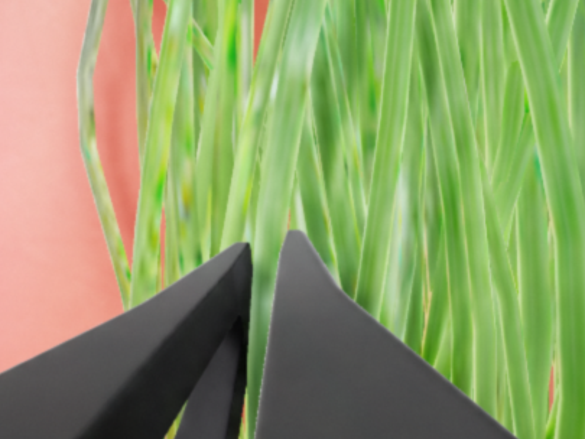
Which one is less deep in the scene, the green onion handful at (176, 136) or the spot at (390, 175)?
spot at (390, 175)
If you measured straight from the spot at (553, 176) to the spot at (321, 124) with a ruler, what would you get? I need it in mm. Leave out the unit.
44
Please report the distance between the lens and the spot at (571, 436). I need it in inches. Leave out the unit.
2.7
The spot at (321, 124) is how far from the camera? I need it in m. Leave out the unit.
0.088
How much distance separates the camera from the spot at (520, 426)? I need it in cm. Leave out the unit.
8.2
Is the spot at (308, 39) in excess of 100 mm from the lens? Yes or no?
No.
